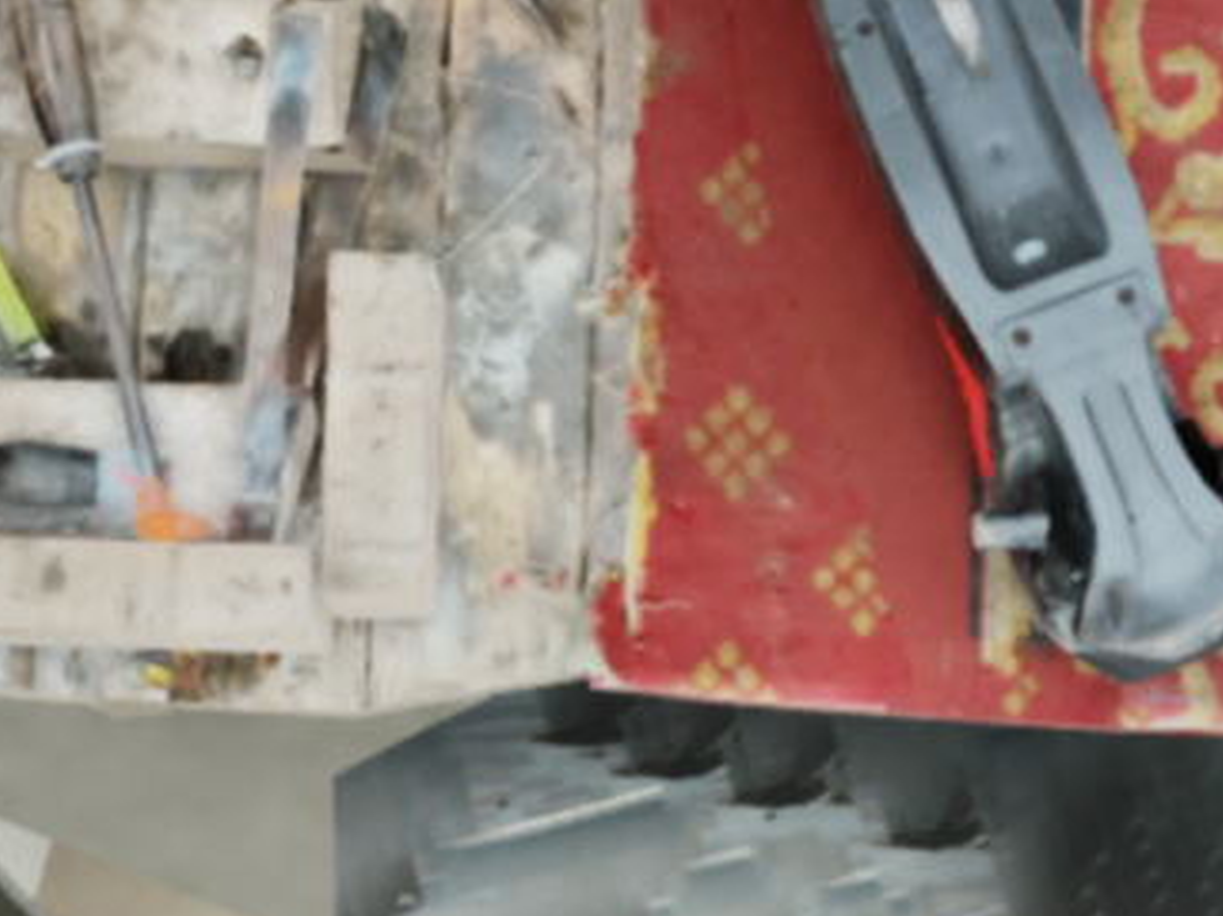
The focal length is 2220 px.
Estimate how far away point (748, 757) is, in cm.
165.1
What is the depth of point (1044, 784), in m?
1.665
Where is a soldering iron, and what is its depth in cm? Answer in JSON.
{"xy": [41, 61], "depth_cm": 125.0}
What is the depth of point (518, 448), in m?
1.347
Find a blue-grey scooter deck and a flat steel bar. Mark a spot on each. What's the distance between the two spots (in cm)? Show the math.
Blue-grey scooter deck: pixel (1031, 298), depth ≈ 129.5 cm
Flat steel bar: pixel (291, 101), depth ≈ 129.8 cm
Offset in the image plane ≈ 44.8 cm
Depth offset = 129.8 - 129.5 = 0.3 cm
Straight-line distance = √(offset in the image plane² + depth offset²) = √(44.8² + 0.3²) = 44.8 cm
